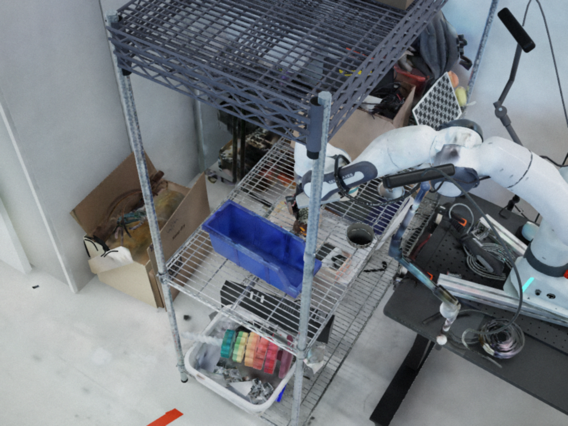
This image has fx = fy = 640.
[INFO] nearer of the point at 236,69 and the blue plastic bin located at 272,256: the point at 236,69
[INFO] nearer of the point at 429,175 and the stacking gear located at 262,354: the point at 429,175
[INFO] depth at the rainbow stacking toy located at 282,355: 223 cm
